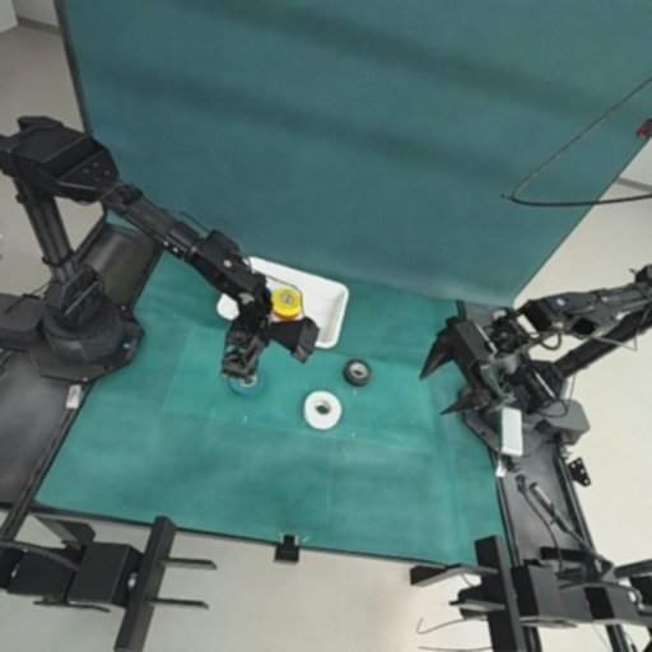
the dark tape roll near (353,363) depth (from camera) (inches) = 36.3
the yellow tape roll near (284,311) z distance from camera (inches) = 38.4
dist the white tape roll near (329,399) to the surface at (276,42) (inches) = 28.0
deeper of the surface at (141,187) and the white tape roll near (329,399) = surface at (141,187)
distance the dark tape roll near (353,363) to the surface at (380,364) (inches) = 3.1
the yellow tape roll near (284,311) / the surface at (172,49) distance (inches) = 22.8
